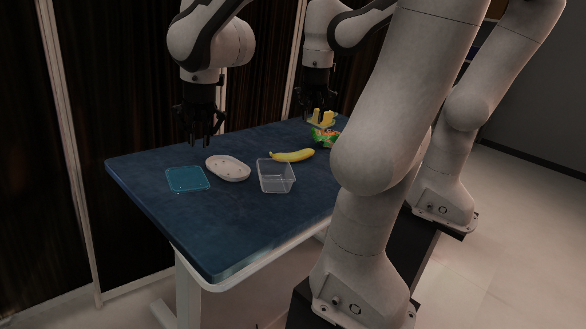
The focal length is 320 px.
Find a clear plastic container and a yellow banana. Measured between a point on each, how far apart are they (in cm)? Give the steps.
Clear plastic container: at (282, 181), depth: about 93.5 cm
Yellow banana: at (305, 154), depth: about 117.2 cm
Gap across the image: about 11.7 cm
Depth gap = 117.2 - 93.5 = 23.7 cm
Straight-line distance = sqrt(gap across the image^2 + depth gap^2) = sqrt(11.7^2 + 23.7^2) = 26.4 cm
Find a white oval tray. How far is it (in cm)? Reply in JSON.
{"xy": [217, 165], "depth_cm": 106.2}
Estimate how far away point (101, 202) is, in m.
1.138
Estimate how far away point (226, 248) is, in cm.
73.4
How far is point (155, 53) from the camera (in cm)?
102.7
